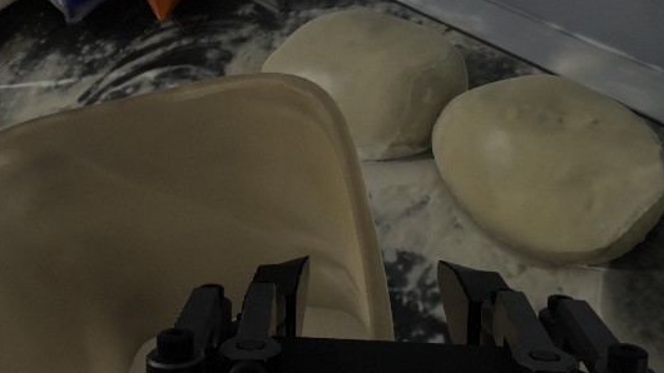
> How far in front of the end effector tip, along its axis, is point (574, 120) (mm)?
257 millimeters more.
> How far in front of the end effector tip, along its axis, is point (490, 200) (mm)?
257 millimeters more.
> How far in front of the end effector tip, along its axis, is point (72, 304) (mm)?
83 millimeters more.
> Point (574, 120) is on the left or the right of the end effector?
Right, judging by the image.
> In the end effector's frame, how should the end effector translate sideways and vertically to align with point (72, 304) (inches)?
Move the gripper 6 inches to the left and 2 inches down.
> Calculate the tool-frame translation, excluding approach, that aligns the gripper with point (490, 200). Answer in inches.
Aligning the claw with point (490, 200) in the gripper's frame takes 4 inches to the right and 1 inch down.
